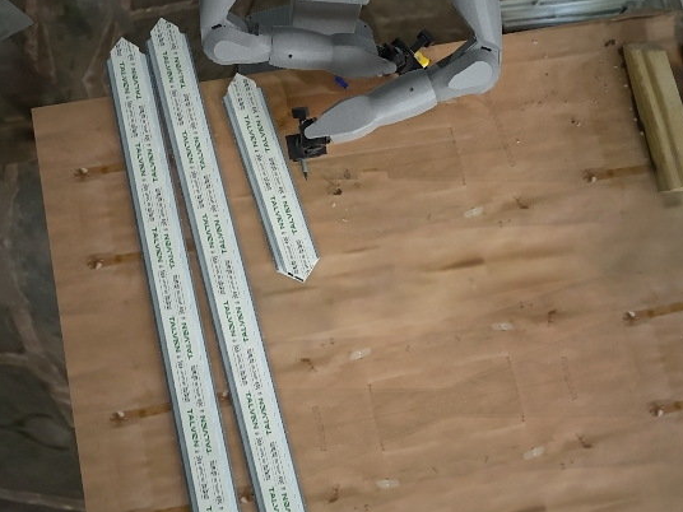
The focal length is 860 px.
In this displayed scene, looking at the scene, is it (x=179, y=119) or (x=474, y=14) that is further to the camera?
(x=179, y=119)

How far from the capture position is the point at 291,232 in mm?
2305

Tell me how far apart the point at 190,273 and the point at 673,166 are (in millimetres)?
1387

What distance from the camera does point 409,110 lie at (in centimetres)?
211.7

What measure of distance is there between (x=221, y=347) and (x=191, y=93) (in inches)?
27.67

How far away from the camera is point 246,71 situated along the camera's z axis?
10.203 ft

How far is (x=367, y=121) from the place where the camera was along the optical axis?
211.3cm

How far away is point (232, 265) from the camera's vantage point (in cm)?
226.4

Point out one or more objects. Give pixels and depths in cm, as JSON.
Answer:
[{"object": "long white profile", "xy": [128, 99], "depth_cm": 233.4}, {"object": "short white profile", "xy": [297, 237], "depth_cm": 230.4}, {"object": "yellowish-brown block", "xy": [647, 59], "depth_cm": 254.5}]

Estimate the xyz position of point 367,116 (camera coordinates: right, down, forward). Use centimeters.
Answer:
(6.4, -34.1, 211.4)

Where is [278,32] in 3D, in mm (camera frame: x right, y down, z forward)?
(-159, -566, 2176)

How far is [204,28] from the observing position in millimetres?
2134

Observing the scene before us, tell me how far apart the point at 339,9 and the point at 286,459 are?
1202mm

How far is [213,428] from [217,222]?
0.54 m

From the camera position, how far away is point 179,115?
2342 millimetres

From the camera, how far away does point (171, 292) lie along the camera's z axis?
2228 mm

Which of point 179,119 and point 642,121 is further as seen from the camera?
point 642,121

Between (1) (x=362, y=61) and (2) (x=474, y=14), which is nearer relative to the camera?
(2) (x=474, y=14)
